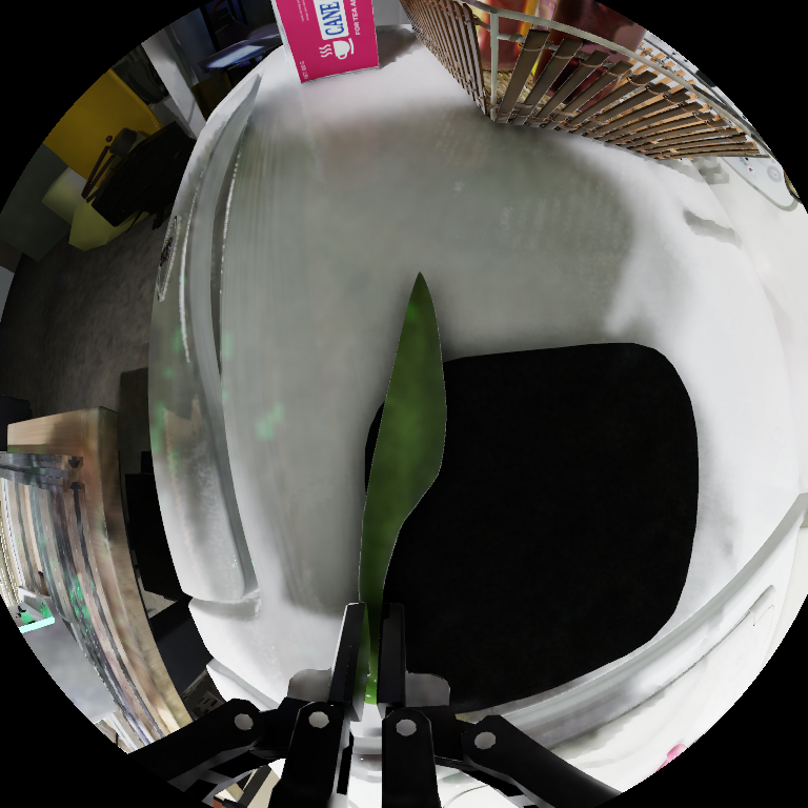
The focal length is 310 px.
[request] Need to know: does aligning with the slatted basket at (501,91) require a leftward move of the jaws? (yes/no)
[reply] No
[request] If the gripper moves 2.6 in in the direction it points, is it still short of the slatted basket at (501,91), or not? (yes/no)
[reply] Yes
